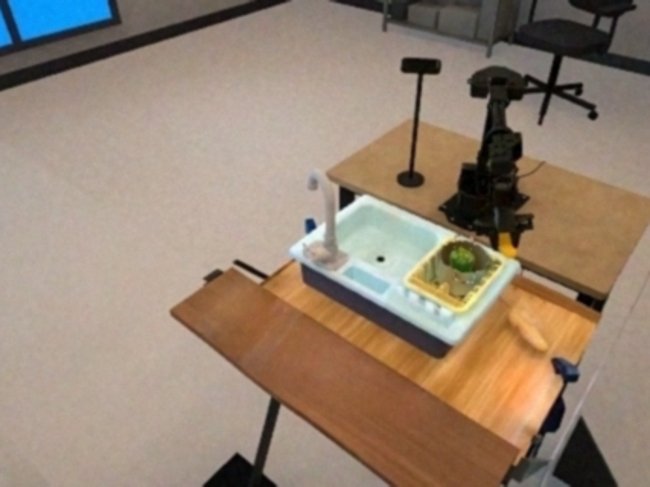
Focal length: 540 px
Query: Distance between the grey faucet spout at pixel (318, 253) and the blue sink at pixel (369, 236) please
1. 12.4 cm 2. 22.5 cm
Result: 2
Query: Distance of the grey faucet spout at pixel (318, 253) from the lens?
1. 147.8 cm 2. 101.2 cm
Result: 2
Query: Depth reading at the blue sink at pixel (369, 236)?
1. 234.0 cm 2. 120.5 cm
Result: 2
Query: What distance is the surface at (612, 268) from the camera at?
1. 82.1 cm 2. 117.8 cm 3. 169.2 cm
Result: 2
Query: distance from camera to the elongated lumpy food at pixel (535, 337)?
1. 55.1 cm 2. 96.1 cm
Result: 2
Query: Which of these two is further from the camera: the surface at (589, 259), the yellow dish rack at pixel (451, 302)?
1. the surface at (589, 259) 2. the yellow dish rack at pixel (451, 302)
Result: 1
